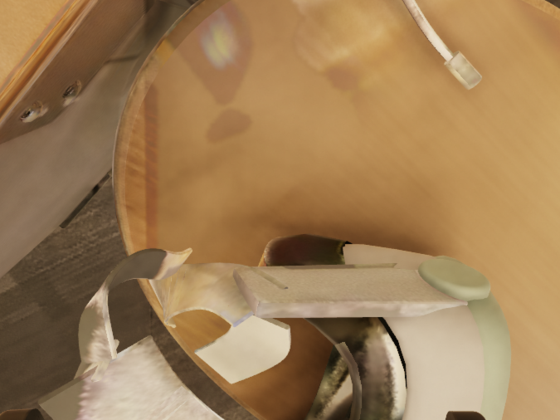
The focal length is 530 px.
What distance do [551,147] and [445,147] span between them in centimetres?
6.0

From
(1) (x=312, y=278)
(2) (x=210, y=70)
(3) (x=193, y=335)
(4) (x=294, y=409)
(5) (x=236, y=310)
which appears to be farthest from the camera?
(4) (x=294, y=409)

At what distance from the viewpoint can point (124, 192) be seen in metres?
0.27

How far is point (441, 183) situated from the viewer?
295 mm

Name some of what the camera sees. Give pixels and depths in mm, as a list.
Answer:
- white vr headset (434, 354): 221 mm

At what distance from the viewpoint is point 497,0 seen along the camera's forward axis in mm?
259

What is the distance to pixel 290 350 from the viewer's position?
329mm

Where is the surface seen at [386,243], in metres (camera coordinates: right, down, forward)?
(0.062, 0.020, 0.307)

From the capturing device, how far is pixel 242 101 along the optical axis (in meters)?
0.26

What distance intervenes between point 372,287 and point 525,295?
148 millimetres

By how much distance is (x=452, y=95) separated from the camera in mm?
276

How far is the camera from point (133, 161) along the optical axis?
0.859 feet

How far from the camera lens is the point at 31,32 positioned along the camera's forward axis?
0.516ft

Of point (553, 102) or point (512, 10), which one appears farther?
point (553, 102)

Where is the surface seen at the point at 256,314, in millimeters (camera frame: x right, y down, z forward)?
(-8, 37, 189)

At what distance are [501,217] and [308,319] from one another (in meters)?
0.14

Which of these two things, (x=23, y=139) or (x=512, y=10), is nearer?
(x=23, y=139)
